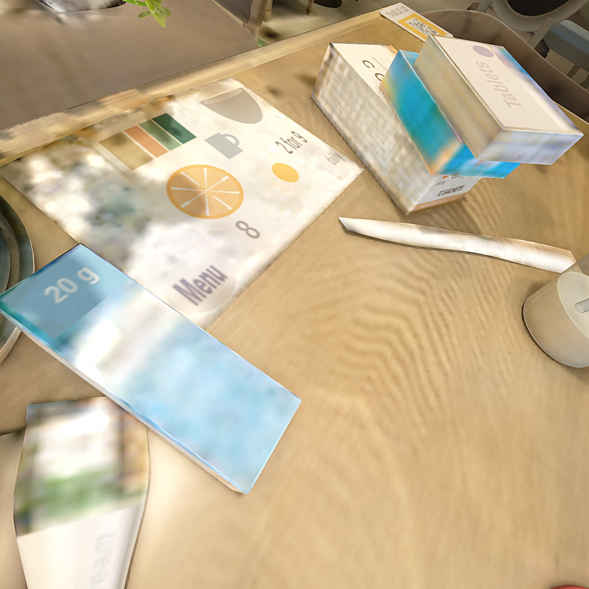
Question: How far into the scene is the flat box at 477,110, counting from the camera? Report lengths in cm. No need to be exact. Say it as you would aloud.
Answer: twenty centimetres

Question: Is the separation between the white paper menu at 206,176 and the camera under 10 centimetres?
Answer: no

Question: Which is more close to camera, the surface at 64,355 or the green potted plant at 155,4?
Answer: the surface at 64,355

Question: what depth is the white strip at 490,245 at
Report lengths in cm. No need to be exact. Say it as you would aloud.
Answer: twenty-eight centimetres

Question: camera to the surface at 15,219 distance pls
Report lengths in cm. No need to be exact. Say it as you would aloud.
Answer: sixteen centimetres

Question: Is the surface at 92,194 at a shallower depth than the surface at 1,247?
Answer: no

